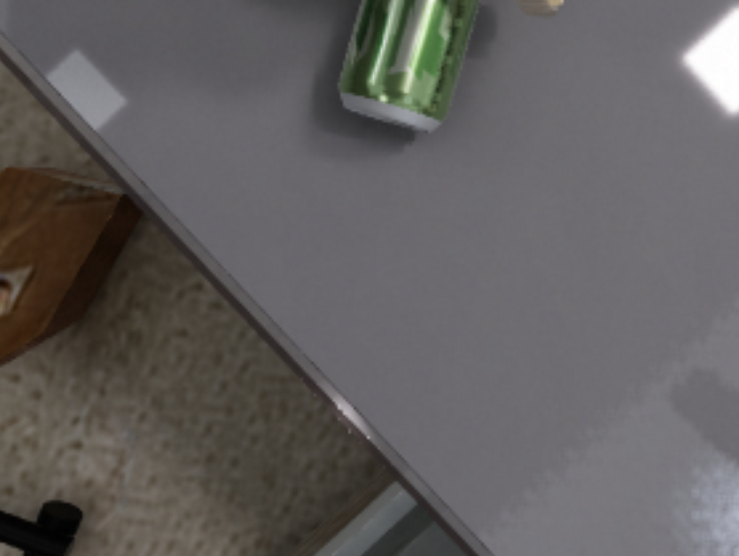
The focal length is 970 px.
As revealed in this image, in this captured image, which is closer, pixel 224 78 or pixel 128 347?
pixel 224 78

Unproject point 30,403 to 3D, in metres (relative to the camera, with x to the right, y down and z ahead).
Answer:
(-0.498, 0.183, 1.508)

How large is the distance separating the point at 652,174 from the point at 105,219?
894 mm

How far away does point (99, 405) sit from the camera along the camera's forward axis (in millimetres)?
1504

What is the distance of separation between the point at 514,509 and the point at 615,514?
65mm

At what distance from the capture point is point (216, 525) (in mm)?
1515

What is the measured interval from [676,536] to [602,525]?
4.9 cm

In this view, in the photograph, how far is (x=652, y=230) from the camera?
0.59 metres

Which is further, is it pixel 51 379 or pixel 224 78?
pixel 51 379

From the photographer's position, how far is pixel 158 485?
4.963 feet

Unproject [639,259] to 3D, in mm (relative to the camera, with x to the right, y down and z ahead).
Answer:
(170, -12, 595)

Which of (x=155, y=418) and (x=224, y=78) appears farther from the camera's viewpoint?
(x=155, y=418)

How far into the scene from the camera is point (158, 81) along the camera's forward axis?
59.6cm

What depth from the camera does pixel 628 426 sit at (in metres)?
0.61

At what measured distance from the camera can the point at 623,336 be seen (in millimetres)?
600

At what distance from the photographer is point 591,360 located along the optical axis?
602 millimetres

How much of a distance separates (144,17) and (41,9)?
0.201 feet
